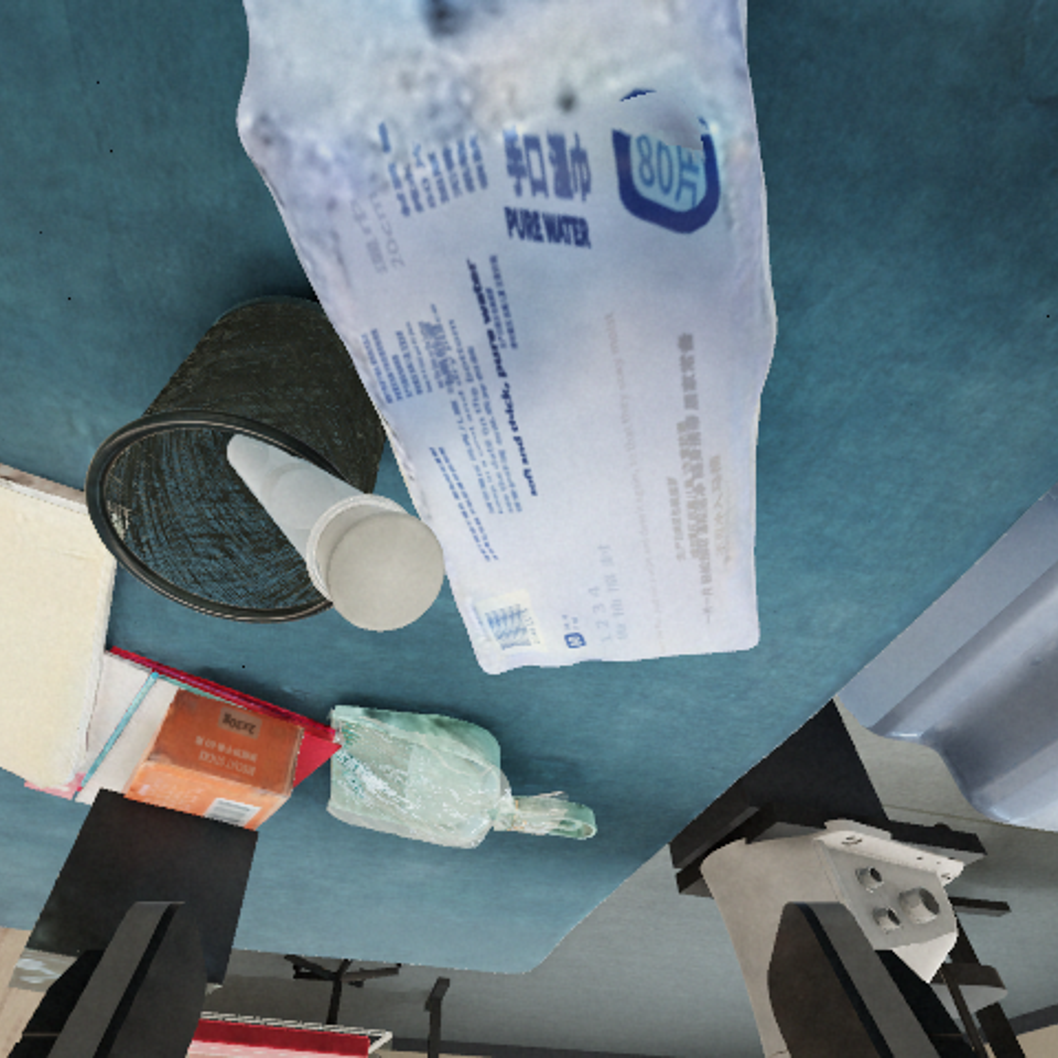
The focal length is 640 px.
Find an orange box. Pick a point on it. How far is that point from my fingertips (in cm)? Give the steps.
Where the fingertips would meet: at (486, 905), depth ≈ 9.9 cm
Orange box: at (241, 743), depth ≈ 40.5 cm
Ahead = object depth − fingertip depth = 40.5 − 9.9 = 30.6 cm
Right of the fingertips ≈ -14.8 cm
Down from the fingertips ≈ 7.8 cm
Total distance = √(ahead² + right² + down²) = √(30.6² + (-14.8)² + 7.8²) = 34.9 cm
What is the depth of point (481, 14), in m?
0.123
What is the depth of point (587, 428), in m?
0.165
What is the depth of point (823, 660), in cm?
40.0
